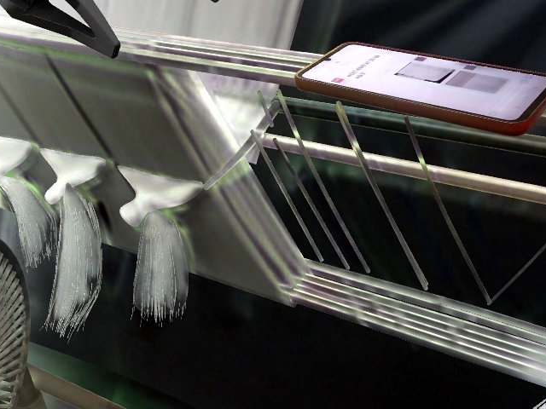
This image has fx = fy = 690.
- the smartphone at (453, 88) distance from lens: 17.6 inches.
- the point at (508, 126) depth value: 15.8 inches.
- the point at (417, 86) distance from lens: 17.9 inches.
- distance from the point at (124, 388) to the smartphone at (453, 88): 49.2 inches.
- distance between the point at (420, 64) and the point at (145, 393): 47.1 inches.
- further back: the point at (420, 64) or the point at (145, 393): The point at (145, 393).
